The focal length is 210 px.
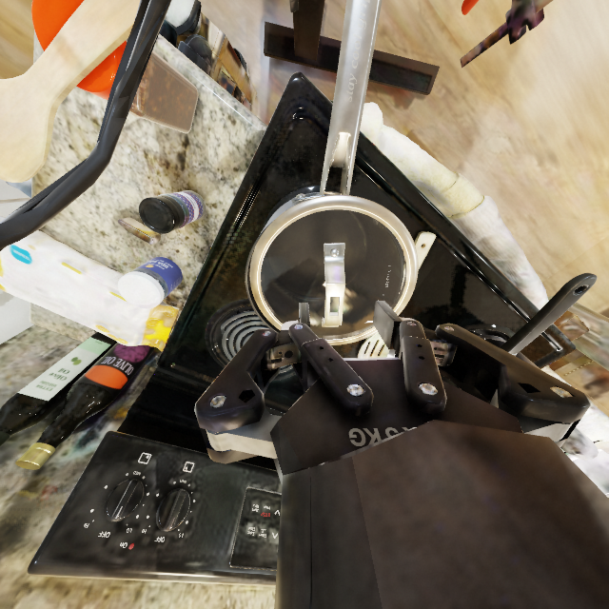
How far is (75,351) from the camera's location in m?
0.436

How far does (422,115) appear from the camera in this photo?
94.6 cm

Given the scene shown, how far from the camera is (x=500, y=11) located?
792mm

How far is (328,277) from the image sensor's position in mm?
189

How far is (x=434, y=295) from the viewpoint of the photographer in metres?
0.397

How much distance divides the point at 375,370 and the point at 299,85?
1.027 feet

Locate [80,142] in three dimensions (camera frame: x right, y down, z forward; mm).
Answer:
(-328, -237, 307)

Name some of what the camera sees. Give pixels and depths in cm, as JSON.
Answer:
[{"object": "dark bottle", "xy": [88, 395], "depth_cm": 37.3}, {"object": "stove knob", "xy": [121, 497], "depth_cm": 30.9}]

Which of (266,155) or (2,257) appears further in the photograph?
(2,257)

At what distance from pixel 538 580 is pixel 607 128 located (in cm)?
189.4

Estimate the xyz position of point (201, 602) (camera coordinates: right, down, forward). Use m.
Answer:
(-0.170, 0.490, 0.346)

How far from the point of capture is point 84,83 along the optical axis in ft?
0.563

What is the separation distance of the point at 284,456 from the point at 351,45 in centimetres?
24.2

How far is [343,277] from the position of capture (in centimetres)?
18.9

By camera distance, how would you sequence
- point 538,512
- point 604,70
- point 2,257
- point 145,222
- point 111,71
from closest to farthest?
point 538,512 < point 111,71 < point 145,222 < point 2,257 < point 604,70

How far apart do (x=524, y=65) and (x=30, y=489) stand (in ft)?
6.320

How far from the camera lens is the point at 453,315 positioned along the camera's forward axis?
0.422m
